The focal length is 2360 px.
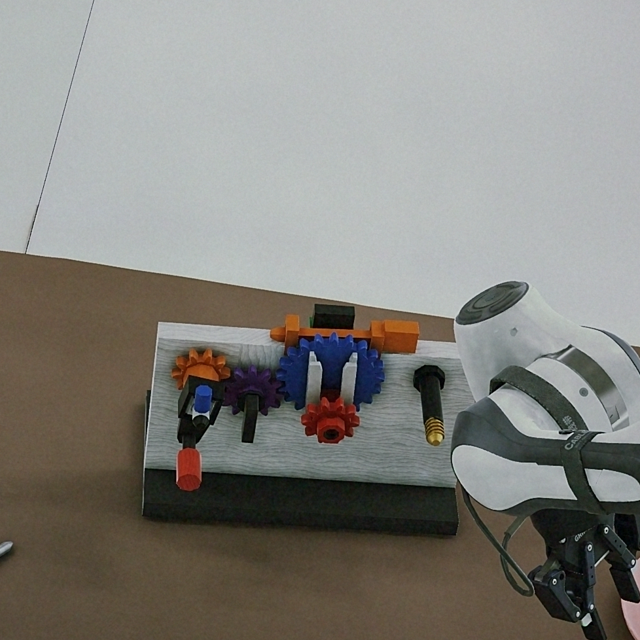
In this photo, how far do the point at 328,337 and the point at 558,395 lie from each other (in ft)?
1.479

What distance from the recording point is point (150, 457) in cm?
239.8

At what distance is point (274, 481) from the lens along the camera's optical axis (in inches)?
95.11

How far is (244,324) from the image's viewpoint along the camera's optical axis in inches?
103.65

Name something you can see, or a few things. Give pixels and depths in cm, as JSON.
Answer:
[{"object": "wedge", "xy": [395, 333], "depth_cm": 230.7}, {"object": "purple gear", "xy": [258, 381], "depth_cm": 231.8}, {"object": "red gear", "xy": [338, 423], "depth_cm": 229.2}, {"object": "blue gear wheel", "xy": [324, 366], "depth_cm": 230.9}, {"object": "pinion", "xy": [202, 363], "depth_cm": 230.1}, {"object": "crank", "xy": [188, 480], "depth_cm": 225.3}]

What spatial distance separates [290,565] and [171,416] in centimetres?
19.1

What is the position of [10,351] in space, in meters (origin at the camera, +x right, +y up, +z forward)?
(-0.335, -0.034, 2.551)

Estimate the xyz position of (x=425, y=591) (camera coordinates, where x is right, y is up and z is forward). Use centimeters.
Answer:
(10.5, -27.1, 235.2)

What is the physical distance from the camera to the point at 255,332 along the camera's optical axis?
2.320 m

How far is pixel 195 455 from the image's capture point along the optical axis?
226.9cm

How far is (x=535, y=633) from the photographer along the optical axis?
2.327m

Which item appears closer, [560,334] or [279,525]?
[560,334]

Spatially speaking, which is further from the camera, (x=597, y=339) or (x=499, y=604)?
(x=499, y=604)

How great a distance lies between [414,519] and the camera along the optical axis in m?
2.400

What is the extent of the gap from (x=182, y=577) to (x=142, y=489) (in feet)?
0.417

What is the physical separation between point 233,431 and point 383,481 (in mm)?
171

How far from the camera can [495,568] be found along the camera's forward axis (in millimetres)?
2388

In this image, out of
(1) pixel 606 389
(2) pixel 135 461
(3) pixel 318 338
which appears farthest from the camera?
(2) pixel 135 461
